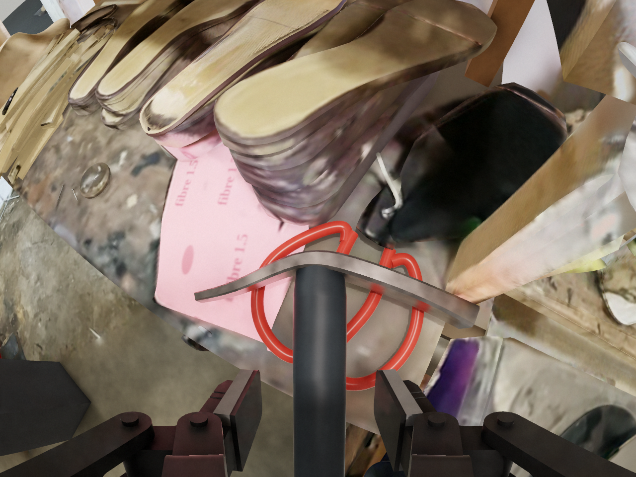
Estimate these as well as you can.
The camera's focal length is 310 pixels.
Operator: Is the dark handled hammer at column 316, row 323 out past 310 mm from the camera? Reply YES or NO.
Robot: NO
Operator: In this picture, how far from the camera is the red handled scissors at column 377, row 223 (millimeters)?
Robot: 211 mm
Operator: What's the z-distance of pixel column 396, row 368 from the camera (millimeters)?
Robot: 183 mm
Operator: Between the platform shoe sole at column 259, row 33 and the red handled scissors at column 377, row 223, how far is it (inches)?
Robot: 7.4 in
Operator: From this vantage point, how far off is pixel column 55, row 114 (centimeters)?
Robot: 26.1 cm
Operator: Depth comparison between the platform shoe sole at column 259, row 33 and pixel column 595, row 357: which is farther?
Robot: pixel column 595, row 357
